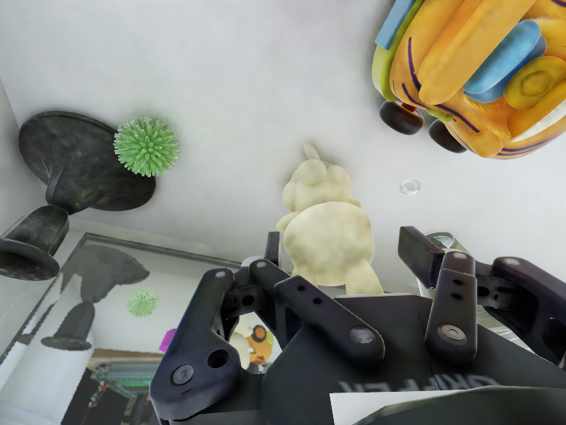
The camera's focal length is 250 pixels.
At what distance from the camera does pixel (183, 389) appear?
A. 62 mm
B. 130 mm
A
What is the distance between the yellow bunny toy at (344, 243) and the green spiky ball at (144, 144), measured point to point?
A. 89 mm
B. 138 mm
C. 213 mm
B
Along the viewing direction, how far away is the green spiky ball at (144, 144)?
A. 156 mm
B. 334 mm
C. 73 mm
A
Which one is closer to the lens, pixel (404, 1) or pixel (512, 368), in this image?
A. pixel (404, 1)
B. pixel (512, 368)
B
Could you tell me how far apart pixel (404, 1) and pixel (481, 354) really are?
A. 148 mm
B. 70 mm
A
